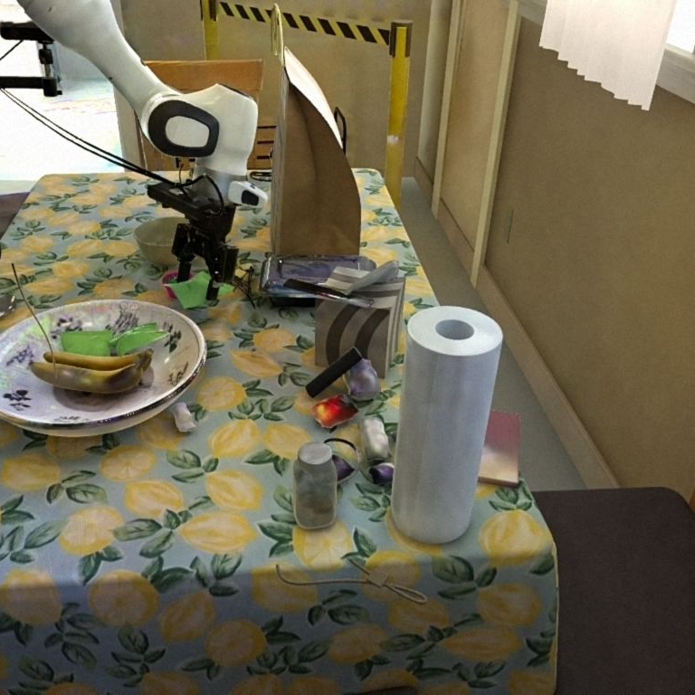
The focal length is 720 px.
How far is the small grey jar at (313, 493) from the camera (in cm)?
87.1
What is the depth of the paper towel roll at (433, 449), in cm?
87.4
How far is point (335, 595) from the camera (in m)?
0.863
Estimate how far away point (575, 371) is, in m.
2.105
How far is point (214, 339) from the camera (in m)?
1.231
